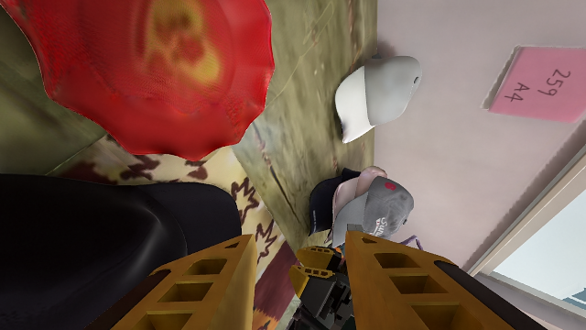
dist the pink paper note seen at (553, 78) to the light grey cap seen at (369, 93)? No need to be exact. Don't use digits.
Thirty-five centimetres.
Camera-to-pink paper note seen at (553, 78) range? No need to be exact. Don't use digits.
Forty-two centimetres.
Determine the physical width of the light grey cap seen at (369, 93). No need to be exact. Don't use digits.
Fourteen centimetres.
